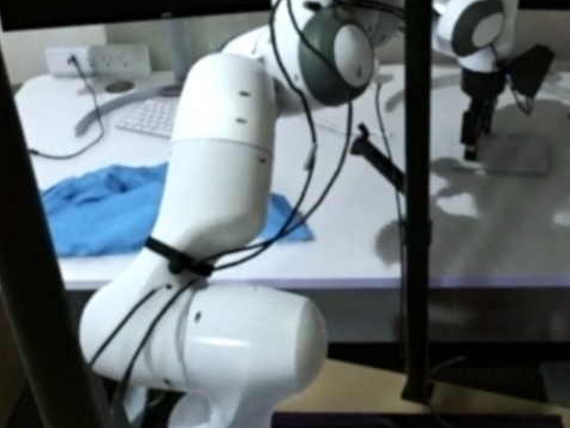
camera depth of the point at <301, 267> ... 4 ft
lens-to-white keyboard at <162, 124> distance ... 5 ft
the point at <52, 226> observed depth ... 4 ft
the flat trackpad at <509, 155> z distance from camera ... 5 ft
Euclidean the flat trackpad at <509, 155>–the point at <118, 82> ... 3 ft
d(the point at <336, 331>, the white keyboard at <162, 124>) ... 3 ft
